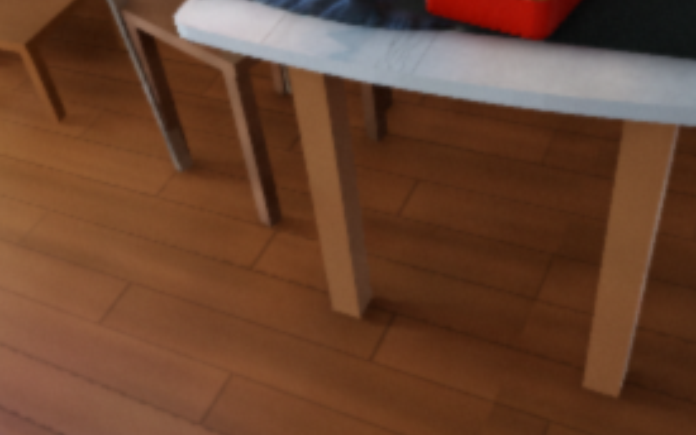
Camera distance of the spot at (x=335, y=355) in metres? Digits only.
1.67
What's nearer the camera in this picture, the spot at (x=545, y=170) or the spot at (x=375, y=324)?
spot at (x=375, y=324)
So how far away from us is the chair at (x=137, y=24) in this picture in metres? Digits only.
1.80
The spot at (x=537, y=238) or the spot at (x=135, y=132), which one's closer?
spot at (x=537, y=238)
How far into the scene is the spot at (x=322, y=388), counting from the camera in metres? Digits only.
1.62
The spot at (x=26, y=365) is how far from the camera in metres? Digits only.
1.73
